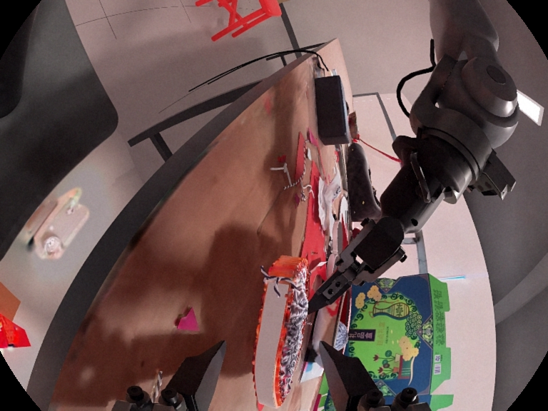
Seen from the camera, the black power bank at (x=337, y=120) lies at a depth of 0.336 metres.
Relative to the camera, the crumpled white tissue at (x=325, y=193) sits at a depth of 0.319 metres.
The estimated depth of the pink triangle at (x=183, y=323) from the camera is 0.090 metres.
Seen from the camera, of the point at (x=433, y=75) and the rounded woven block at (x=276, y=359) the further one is the point at (x=433, y=75).
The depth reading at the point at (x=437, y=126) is 0.136 metres.
